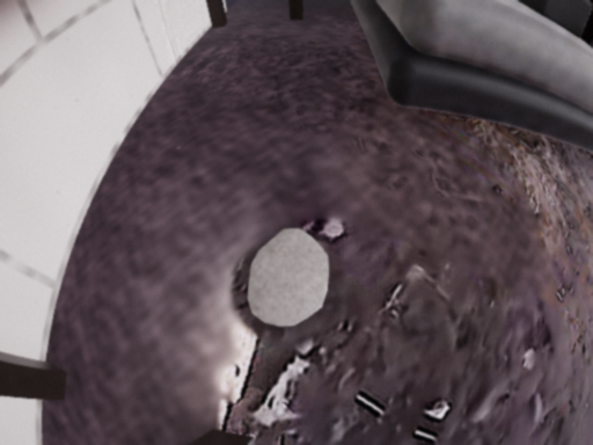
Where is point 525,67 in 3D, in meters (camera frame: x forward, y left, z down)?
(0.180, -0.257, -0.174)

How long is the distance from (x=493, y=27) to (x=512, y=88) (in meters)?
0.086

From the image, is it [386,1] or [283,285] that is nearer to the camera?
[283,285]

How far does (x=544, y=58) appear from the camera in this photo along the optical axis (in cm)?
15.8

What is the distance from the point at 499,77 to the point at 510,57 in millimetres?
35

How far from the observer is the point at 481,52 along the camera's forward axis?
186 millimetres

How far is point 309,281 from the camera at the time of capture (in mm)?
204

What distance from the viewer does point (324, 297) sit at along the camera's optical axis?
0.213 m

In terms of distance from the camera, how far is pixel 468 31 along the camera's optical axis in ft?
0.557

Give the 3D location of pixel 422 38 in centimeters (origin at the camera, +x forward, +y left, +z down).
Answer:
(19.7, -12.5, -18.2)

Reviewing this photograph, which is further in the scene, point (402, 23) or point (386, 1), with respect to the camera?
point (386, 1)

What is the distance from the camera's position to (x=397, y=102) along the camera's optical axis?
0.869 feet

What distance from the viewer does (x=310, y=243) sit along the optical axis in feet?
0.740

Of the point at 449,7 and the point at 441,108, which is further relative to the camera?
the point at 441,108

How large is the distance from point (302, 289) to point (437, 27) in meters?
0.270

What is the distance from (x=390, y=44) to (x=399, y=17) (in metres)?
0.044

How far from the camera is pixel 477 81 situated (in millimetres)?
214
